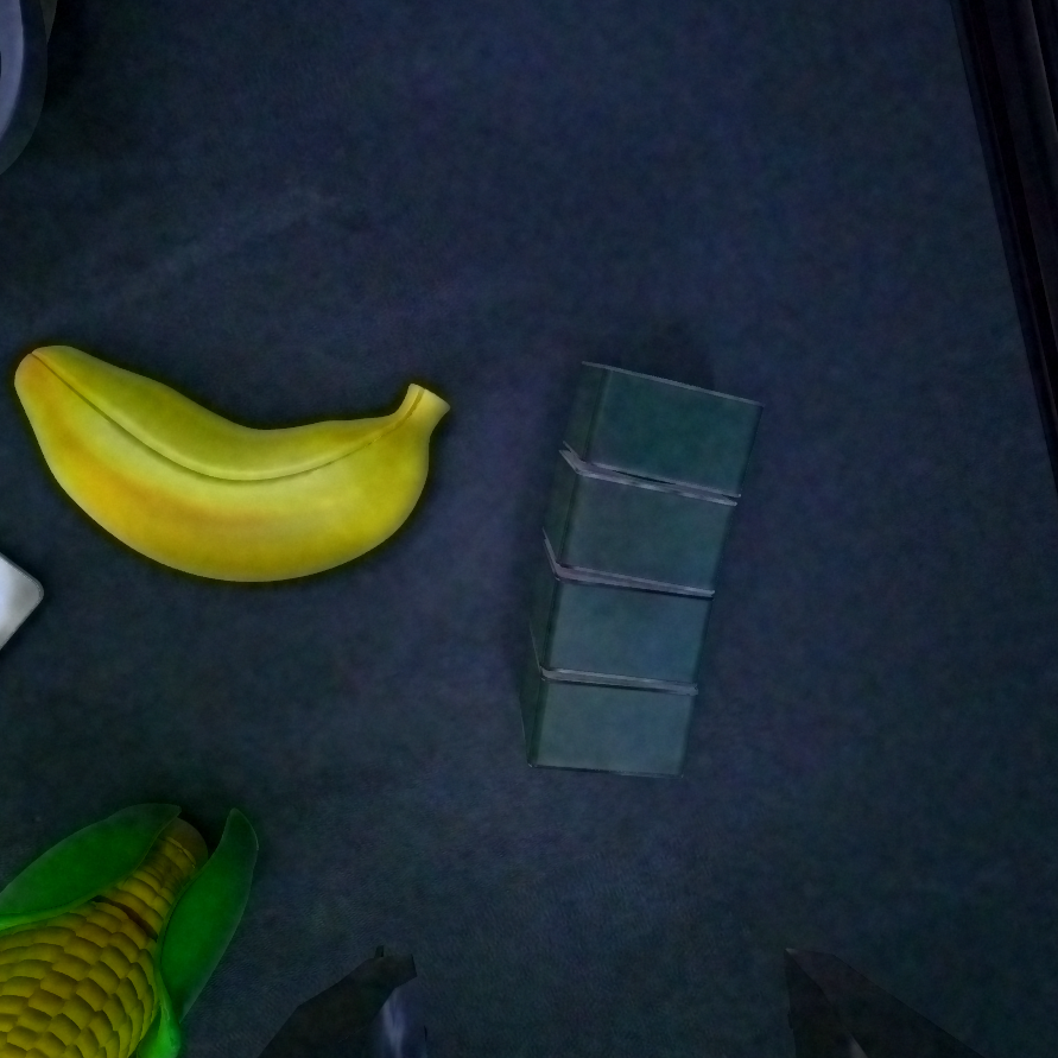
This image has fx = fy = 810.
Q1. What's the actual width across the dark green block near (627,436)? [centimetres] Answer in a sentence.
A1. The physical width of the dark green block near (627,436) comes out to 2 centimetres.

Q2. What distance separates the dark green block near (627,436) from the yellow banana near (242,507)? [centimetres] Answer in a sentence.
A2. Going straight from the dark green block near (627,436) to the yellow banana near (242,507) covers 8 centimetres.

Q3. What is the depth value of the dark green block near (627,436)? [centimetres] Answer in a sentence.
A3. From the viewpoint of this photo, the dark green block near (627,436) is 18 centimetres away.

